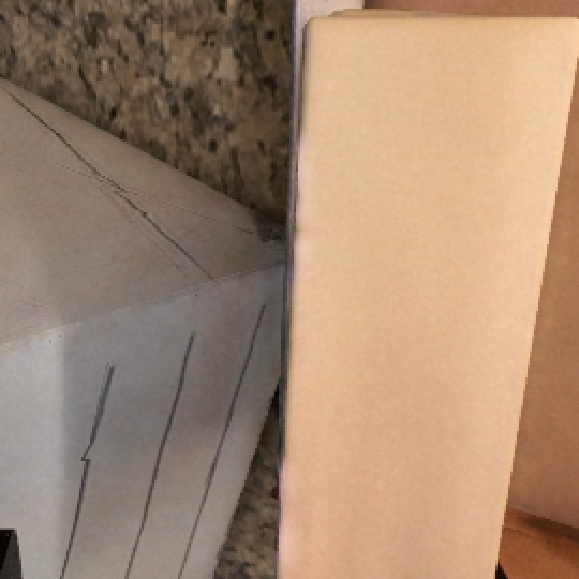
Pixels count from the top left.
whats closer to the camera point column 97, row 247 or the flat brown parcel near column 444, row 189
The flat brown parcel near column 444, row 189
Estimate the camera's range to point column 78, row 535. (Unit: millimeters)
292 mm
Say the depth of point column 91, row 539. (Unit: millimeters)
301 mm
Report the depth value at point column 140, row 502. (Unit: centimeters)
31.9 cm
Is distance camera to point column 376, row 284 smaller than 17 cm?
Yes
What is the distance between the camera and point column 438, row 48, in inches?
3.4 in
